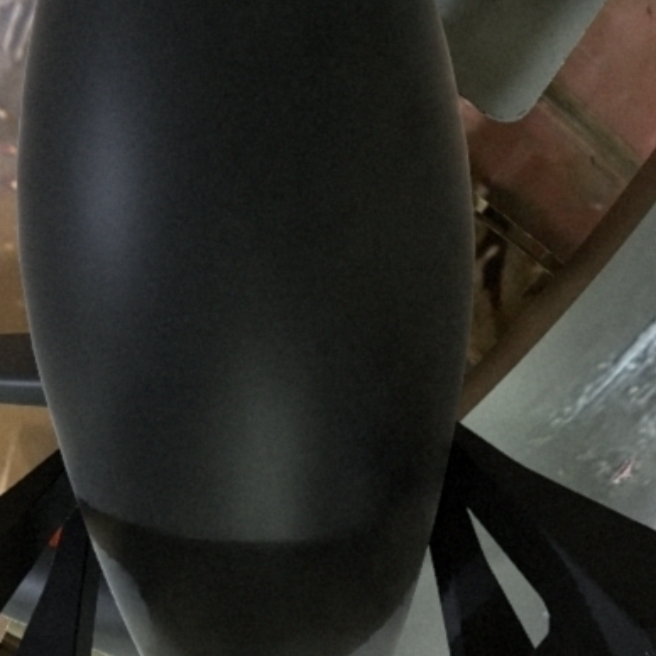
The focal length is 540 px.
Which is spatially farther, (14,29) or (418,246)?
(14,29)

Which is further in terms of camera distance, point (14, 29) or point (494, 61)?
point (494, 61)

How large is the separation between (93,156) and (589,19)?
0.882m

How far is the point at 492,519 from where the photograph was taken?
0.078 metres

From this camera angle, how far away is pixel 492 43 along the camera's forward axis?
27.65 inches

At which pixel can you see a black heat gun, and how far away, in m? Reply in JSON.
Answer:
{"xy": [261, 259], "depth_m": 0.047}

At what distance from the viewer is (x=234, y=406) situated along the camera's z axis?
5.2 centimetres

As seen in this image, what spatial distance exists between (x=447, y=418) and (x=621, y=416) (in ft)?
0.476

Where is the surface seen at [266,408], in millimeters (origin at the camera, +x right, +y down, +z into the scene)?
(-6, 8, 53)

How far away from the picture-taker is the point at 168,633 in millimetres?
79

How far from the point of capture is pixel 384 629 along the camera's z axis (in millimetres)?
91

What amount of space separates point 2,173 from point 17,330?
6.2cm

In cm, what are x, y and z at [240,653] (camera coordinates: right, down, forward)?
(-1.3, 5.4, 7.7)

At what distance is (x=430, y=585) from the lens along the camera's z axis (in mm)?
237

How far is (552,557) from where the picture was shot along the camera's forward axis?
0.200ft

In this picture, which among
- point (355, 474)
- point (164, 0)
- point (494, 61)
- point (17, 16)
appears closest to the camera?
point (164, 0)

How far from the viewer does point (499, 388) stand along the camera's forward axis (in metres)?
0.175
